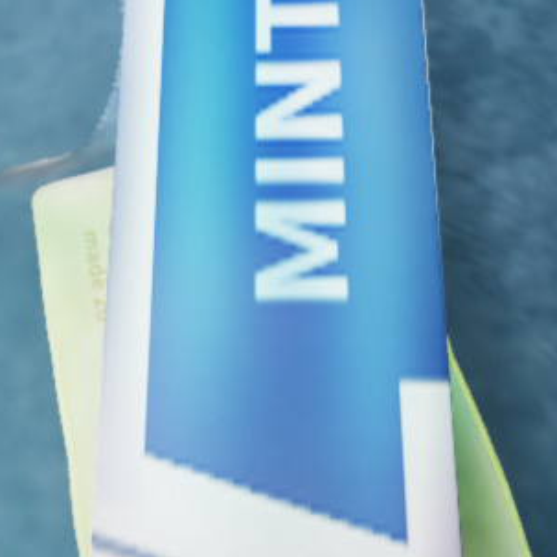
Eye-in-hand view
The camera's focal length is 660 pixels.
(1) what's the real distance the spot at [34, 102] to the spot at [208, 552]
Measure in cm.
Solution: Around 18.0 centimetres.
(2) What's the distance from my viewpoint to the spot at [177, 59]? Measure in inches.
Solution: Around 4.3 inches.
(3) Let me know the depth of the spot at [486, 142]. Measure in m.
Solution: Around 0.217 metres.
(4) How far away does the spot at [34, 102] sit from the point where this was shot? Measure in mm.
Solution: Around 228 millimetres.
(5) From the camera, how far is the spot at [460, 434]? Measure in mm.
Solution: Around 138 millimetres.
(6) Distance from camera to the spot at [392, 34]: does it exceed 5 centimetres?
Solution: Yep.
